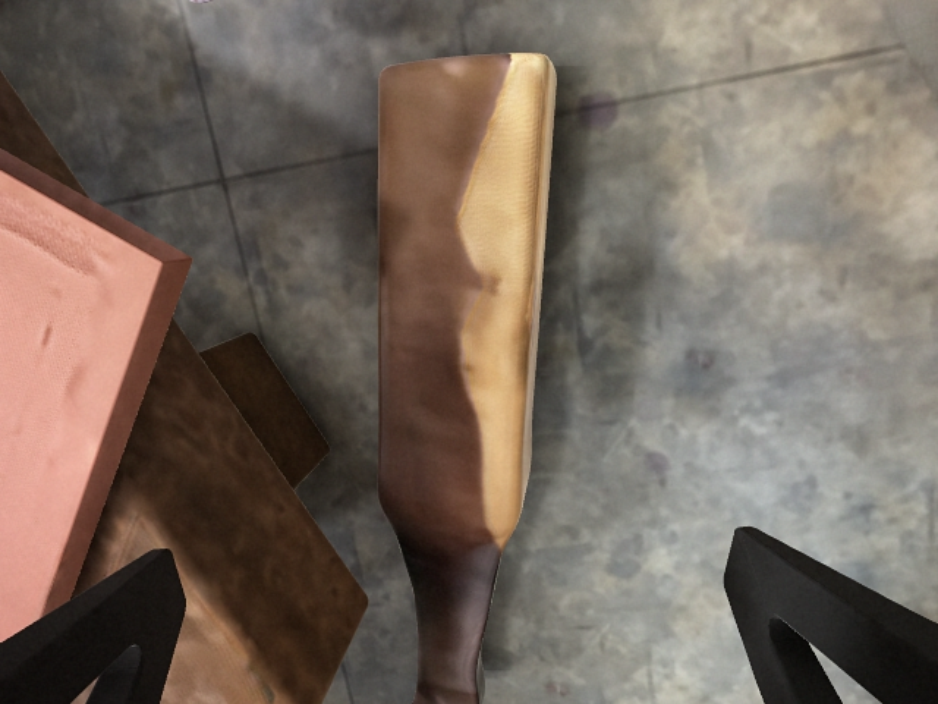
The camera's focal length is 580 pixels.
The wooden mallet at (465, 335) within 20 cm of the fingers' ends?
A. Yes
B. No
A.
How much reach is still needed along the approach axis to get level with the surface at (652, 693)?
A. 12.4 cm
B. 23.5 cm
A.
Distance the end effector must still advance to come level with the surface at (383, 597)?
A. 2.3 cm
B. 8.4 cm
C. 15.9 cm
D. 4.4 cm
C.
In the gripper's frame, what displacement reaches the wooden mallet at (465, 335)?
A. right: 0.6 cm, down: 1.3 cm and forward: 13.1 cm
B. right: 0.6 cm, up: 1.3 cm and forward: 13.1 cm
A.
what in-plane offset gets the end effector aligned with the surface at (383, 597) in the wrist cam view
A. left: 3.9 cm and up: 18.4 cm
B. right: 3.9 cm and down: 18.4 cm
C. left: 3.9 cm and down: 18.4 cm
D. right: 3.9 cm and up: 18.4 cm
C.
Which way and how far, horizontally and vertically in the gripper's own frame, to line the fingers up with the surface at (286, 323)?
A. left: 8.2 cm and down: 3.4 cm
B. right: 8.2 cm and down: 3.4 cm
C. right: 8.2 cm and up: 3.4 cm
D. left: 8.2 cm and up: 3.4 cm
A.
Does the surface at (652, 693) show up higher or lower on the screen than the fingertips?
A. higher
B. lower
B.
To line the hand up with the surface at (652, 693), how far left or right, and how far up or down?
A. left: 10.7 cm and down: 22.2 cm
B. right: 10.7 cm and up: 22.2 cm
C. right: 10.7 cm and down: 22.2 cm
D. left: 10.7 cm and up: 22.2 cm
C.
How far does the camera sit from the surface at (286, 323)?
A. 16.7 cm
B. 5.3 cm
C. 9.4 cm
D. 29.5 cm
D.
